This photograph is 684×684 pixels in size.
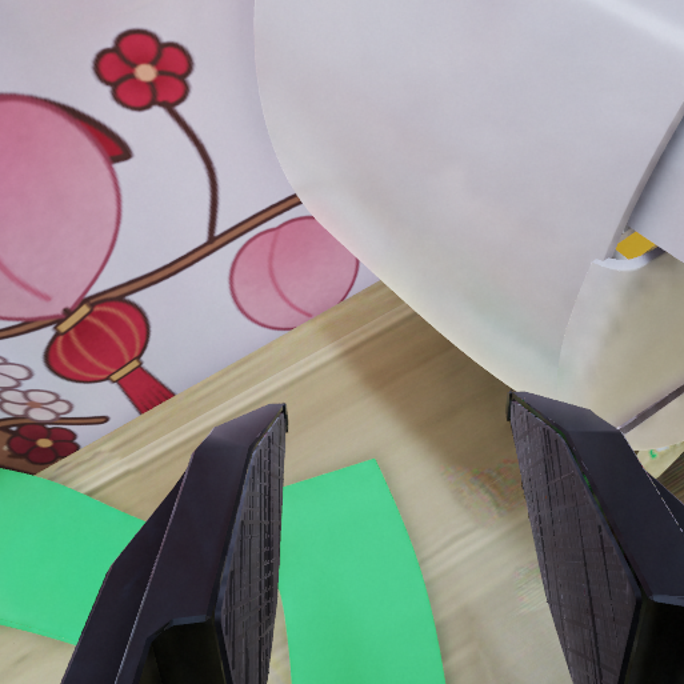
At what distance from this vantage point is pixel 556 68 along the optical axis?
12.3cm

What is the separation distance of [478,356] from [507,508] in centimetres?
10.4

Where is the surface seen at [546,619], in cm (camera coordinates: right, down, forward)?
(7.8, 10.6, 25.0)

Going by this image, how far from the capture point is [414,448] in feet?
0.99

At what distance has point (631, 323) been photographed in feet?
0.47

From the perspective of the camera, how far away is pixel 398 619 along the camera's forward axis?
0.852 ft

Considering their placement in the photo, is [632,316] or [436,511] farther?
[436,511]

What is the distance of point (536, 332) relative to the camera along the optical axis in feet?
0.52

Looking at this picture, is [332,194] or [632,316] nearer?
[632,316]

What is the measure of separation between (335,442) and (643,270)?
205mm

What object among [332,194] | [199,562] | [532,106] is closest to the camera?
[199,562]

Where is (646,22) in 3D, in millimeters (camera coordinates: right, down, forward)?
(54, -57, 111)

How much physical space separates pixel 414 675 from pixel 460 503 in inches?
2.74

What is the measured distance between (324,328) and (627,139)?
0.808 ft

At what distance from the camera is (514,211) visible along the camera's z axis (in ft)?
0.46

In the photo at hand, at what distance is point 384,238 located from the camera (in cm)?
19.3

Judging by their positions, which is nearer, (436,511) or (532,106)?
(532,106)

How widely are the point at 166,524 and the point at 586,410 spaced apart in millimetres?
58

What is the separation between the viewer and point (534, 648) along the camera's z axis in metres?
0.25

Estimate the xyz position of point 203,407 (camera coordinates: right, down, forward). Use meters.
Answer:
(-0.072, 0.034, 0.343)

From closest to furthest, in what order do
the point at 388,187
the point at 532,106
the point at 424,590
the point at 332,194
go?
the point at 532,106 → the point at 388,187 → the point at 332,194 → the point at 424,590

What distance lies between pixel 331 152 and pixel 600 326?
0.319ft

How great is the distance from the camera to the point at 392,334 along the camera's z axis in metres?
0.34
